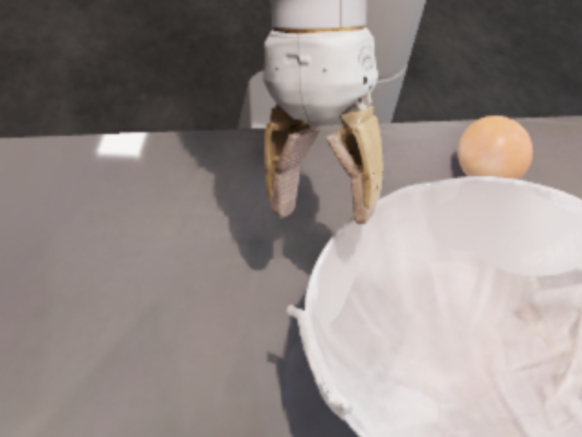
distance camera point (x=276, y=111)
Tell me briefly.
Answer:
About 0.615m.
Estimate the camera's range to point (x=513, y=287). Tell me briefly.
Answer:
Depth: 0.701m.
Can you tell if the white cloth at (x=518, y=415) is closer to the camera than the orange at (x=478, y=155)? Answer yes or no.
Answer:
Yes
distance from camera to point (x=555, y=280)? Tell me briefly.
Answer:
Roughly 0.679m.
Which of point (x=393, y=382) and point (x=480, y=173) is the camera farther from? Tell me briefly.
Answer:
Point (x=480, y=173) is the more distant one.
